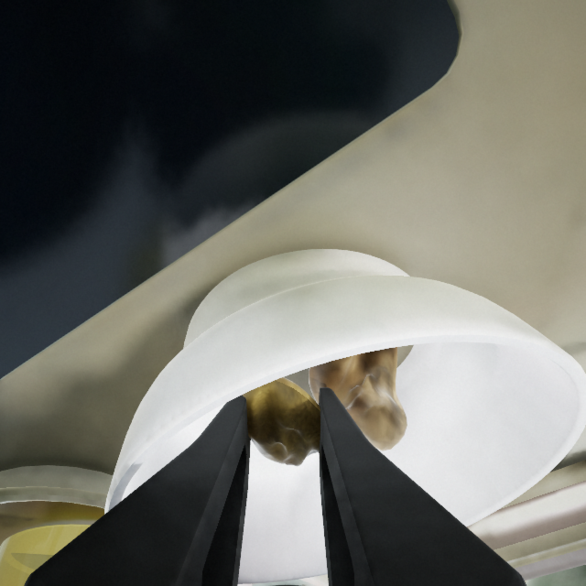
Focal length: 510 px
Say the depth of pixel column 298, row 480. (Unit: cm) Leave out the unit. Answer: 17.0
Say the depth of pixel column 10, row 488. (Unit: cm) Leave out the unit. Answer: 18.0
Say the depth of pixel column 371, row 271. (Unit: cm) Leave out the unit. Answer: 12.5
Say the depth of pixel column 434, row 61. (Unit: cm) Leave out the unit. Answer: 9.4
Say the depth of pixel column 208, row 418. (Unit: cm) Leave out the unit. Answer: 15.4
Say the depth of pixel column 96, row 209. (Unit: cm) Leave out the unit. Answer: 11.2
